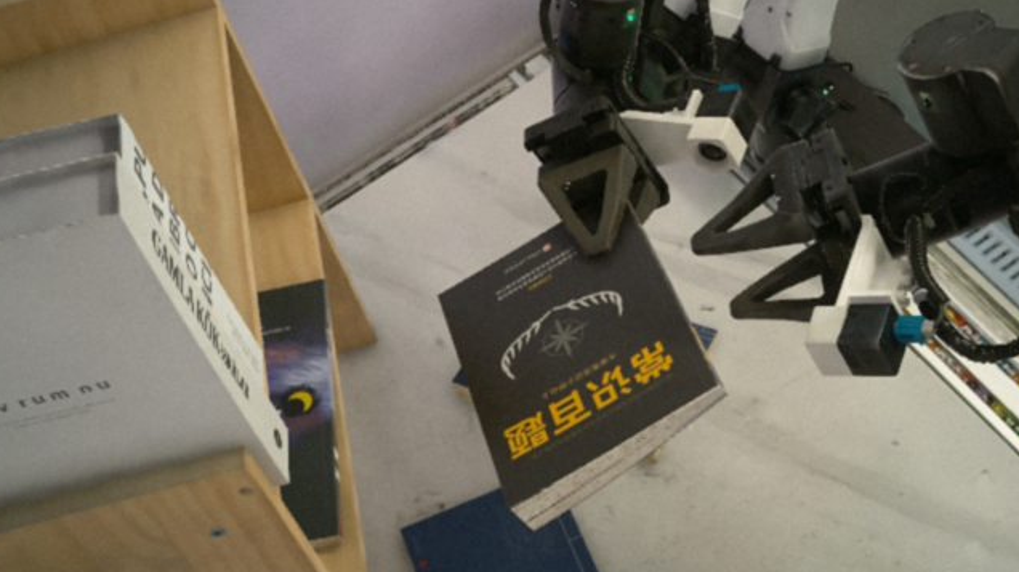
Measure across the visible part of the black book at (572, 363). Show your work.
Actual size ≈ 14.8 cm
Endpoints: (476, 413), (684, 307)
Apparent size = √((684 − 476)² + (413 − 307)²) = 233 px
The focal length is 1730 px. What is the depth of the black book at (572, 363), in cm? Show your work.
Depth = focal length × actual size / apparent size = 1730 × 14.8 / 233 = 109.9 cm
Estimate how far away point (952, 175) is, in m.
0.98
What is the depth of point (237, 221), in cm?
104.1
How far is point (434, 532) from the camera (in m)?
1.37
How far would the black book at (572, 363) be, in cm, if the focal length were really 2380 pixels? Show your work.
Depth = focal length × actual size / apparent size = 2380 × 14.8 / 233 = 151.2 cm
